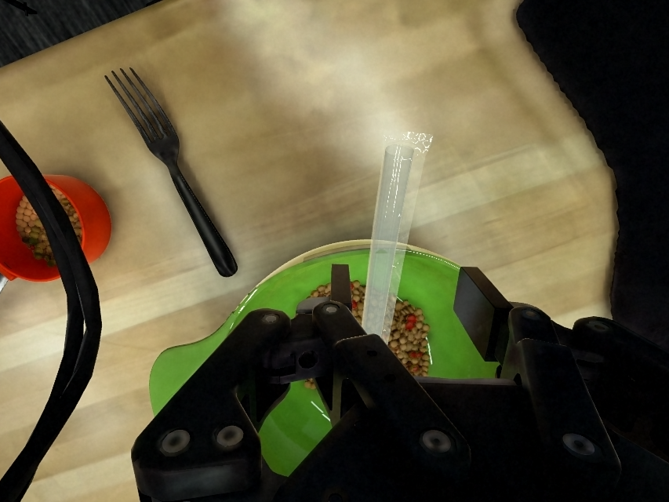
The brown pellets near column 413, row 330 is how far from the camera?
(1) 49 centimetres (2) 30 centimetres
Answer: 2
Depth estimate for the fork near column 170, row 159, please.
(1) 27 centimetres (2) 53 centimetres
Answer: 1
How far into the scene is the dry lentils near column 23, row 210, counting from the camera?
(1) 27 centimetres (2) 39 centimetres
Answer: 1
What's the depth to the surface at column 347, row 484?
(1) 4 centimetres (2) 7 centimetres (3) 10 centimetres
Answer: 2
